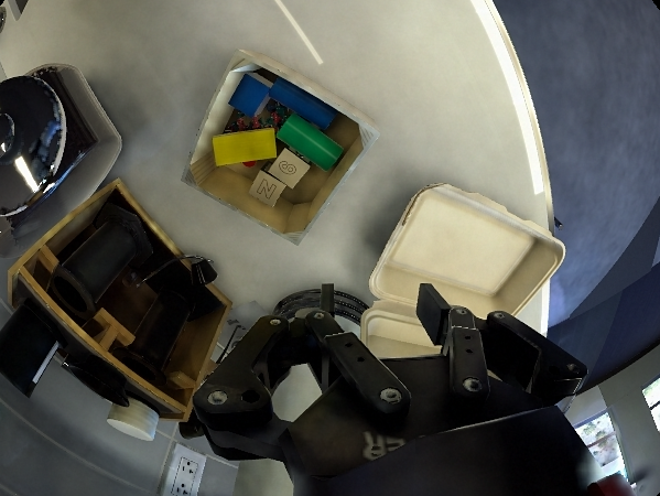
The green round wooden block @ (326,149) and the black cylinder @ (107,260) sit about 28.1 cm from each other.
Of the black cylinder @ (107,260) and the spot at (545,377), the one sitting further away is the black cylinder @ (107,260).
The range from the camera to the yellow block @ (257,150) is 24.1 cm.
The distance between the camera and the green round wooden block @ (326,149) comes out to 23.6 cm.
